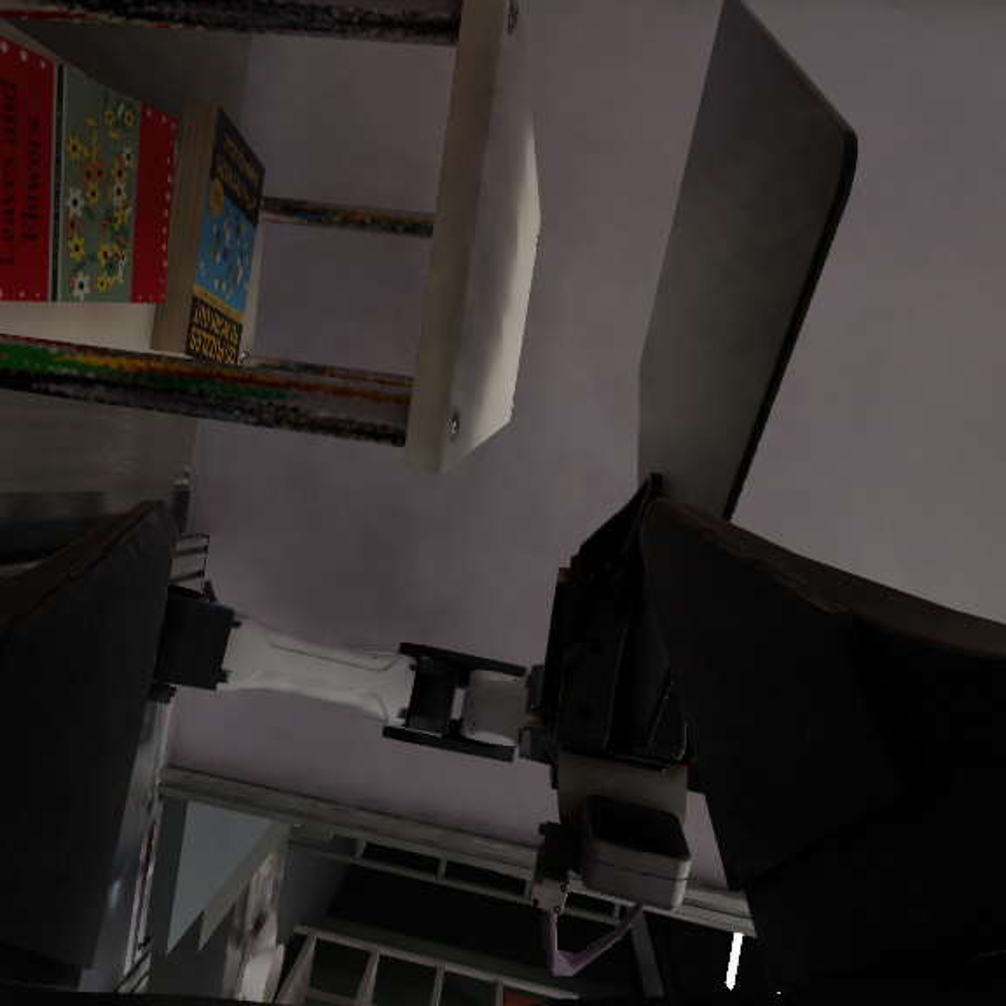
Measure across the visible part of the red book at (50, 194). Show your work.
Physical span ≈ 13.0 cm
Edges: (49, 301), (52, 61)
Apparent span = √((52 − 49)² + (301 − 61)²) = 240 px
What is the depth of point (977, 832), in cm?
6.9
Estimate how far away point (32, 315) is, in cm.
48.8
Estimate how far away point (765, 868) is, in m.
0.106
